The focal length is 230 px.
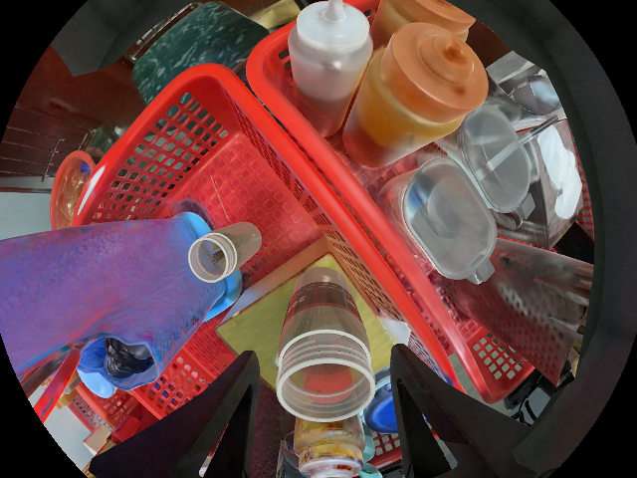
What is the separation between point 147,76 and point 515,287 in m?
0.890

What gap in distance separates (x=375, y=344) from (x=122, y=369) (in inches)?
8.48

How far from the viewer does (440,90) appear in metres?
0.078

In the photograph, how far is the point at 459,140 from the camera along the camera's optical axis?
0.489 feet

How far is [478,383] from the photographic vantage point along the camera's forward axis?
17.2 cm

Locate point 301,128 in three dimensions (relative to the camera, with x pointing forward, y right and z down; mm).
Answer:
(132, -11, -69)

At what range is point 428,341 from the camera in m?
0.157

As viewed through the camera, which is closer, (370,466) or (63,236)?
(63,236)

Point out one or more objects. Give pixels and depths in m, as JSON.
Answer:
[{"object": "perforated metal utensil holder", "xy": [514, 286], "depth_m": 0.158}, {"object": "red basket", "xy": [281, 86], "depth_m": 0.169}, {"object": "clear jar", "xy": [323, 371], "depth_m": 0.103}, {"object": "napkin", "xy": [548, 140], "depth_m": 0.137}, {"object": "orange sauce bottle", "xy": [382, 142], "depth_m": 0.149}]

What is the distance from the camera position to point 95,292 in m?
0.083

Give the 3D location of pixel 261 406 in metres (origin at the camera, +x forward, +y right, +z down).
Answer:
(0.220, -0.069, 0.203)

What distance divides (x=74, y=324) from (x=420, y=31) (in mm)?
227

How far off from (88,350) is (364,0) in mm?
387

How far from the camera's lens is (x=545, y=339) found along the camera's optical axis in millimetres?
105

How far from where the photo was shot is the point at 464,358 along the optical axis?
0.545 ft

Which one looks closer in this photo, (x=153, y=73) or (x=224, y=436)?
(x=224, y=436)

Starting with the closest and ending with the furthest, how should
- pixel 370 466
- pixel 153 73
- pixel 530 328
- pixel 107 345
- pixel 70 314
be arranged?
1. pixel 70 314
2. pixel 107 345
3. pixel 530 328
4. pixel 370 466
5. pixel 153 73

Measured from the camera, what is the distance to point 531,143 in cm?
13.9
